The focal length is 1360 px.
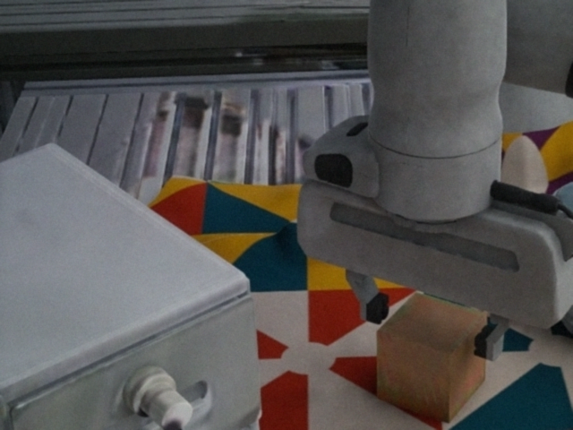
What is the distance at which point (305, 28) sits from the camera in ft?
6.343

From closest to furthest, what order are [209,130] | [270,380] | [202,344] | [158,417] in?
[158,417]
[202,344]
[270,380]
[209,130]

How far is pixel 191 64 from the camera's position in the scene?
1.976m

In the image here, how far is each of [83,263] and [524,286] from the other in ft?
0.947

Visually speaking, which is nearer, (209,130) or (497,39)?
(497,39)

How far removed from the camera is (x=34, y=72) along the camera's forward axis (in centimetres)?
197.5

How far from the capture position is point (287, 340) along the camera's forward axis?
1064 mm

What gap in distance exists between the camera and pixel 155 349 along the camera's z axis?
0.748m

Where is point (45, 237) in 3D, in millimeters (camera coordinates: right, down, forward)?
(-148, 14, 832)

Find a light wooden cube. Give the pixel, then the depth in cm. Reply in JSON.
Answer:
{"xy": [414, 355], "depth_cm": 95.5}

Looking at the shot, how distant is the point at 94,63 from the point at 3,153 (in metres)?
0.626

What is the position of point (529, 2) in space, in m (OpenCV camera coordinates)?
(0.156, -0.136, 0.868)

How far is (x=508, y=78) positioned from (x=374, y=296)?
192 millimetres

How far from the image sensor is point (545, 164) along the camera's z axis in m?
1.182

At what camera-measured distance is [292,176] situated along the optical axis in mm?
1329

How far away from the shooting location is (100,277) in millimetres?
790

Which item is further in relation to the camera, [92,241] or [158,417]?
[92,241]

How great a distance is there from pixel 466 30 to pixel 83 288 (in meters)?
0.274
